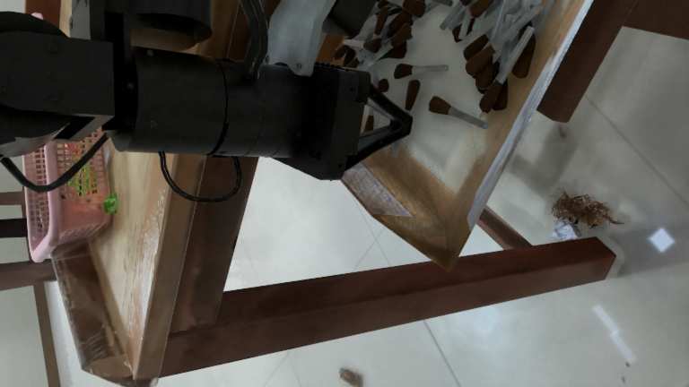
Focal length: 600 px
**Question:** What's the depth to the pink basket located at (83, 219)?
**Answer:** approx. 580 mm

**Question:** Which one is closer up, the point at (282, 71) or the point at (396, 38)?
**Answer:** the point at (282, 71)

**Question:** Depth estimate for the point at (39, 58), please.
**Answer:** approx. 266 mm

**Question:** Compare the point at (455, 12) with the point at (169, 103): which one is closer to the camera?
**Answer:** the point at (169, 103)

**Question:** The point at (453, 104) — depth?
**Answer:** approx. 414 mm

